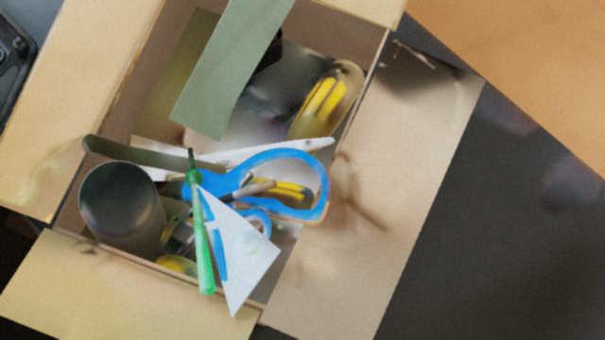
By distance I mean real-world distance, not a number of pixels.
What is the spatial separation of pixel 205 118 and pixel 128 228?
12.3 centimetres

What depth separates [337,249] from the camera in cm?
57.7

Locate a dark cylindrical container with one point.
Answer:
(123, 212)

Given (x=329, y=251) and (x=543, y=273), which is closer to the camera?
(x=329, y=251)

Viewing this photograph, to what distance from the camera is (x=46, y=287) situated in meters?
0.557

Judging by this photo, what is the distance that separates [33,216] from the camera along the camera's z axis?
0.581 m

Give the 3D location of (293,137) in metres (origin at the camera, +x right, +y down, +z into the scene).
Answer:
(-0.006, -0.020, 0.649)

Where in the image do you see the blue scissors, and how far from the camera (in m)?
(226, 184), 0.608 m

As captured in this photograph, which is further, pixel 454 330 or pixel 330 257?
pixel 454 330

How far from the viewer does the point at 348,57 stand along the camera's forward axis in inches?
26.83

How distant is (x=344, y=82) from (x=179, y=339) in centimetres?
19.9

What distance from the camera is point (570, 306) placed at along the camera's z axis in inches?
27.32

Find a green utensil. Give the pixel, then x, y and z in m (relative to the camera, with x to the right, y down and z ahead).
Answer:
(207, 270), at (-0.052, 0.055, 0.567)

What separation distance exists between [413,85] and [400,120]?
0.90 inches

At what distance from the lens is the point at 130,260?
58.0 centimetres

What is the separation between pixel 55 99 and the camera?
61.2 cm

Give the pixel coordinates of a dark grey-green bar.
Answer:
[110,152]

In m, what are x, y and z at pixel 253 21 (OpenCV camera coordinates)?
(-0.029, -0.089, 0.623)

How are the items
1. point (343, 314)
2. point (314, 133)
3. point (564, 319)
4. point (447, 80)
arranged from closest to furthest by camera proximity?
point (343, 314) < point (447, 80) < point (314, 133) < point (564, 319)

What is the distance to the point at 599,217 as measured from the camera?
2.331 ft

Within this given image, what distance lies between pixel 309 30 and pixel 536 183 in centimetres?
19.2

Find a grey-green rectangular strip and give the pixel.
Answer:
(228,76)
